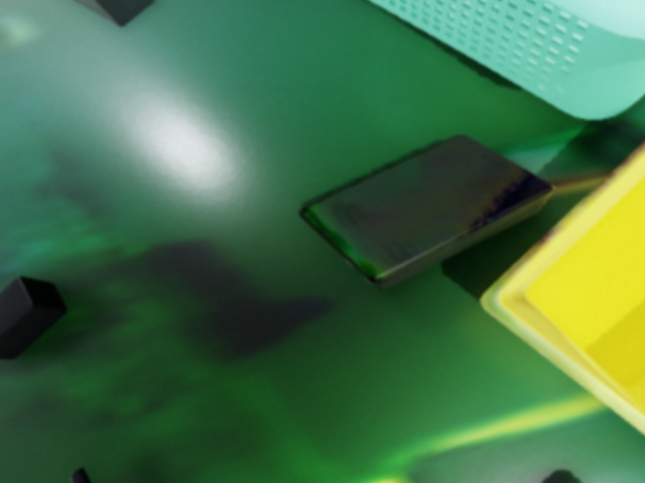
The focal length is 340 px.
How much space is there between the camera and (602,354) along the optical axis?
171mm

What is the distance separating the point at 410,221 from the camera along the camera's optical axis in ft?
0.673

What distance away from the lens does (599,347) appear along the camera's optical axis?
17.3cm

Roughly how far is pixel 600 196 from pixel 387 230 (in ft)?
0.369

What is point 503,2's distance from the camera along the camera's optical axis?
0.664ft

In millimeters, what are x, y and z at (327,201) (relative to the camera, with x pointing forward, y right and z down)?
(228, 8, -23)

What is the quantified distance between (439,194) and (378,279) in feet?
0.212

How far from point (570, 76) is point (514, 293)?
0.451 feet

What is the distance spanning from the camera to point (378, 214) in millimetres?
213

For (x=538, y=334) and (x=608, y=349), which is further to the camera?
(x=608, y=349)

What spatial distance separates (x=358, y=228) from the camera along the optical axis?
0.214 m

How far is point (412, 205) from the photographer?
8.21 inches

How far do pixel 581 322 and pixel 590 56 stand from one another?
0.148 metres

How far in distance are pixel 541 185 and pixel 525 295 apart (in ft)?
0.217

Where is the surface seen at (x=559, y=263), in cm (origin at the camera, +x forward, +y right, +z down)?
(19.6, 15.4, 1.5)

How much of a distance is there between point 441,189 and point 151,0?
1.244 feet

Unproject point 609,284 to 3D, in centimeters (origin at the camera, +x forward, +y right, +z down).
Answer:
(18.3, 17.8, 2.7)

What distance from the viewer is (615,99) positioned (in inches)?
7.78

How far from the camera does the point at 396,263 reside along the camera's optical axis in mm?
199
